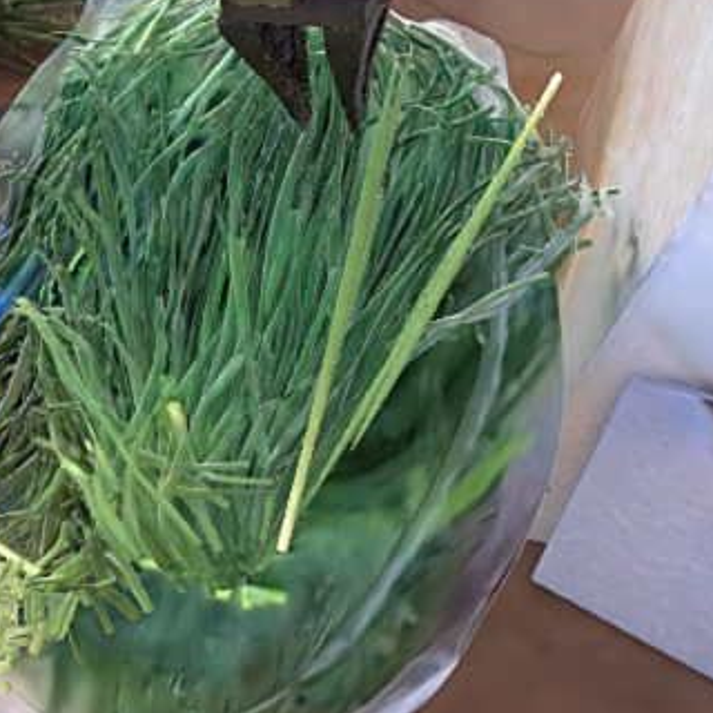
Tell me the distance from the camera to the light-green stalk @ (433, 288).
0.603 metres.
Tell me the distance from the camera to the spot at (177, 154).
0.669 metres.
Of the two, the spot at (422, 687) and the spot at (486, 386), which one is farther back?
The spot at (486, 386).
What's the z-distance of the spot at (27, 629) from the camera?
0.531 metres.
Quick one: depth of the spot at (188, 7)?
0.715 metres.
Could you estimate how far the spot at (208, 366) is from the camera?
0.626 metres.
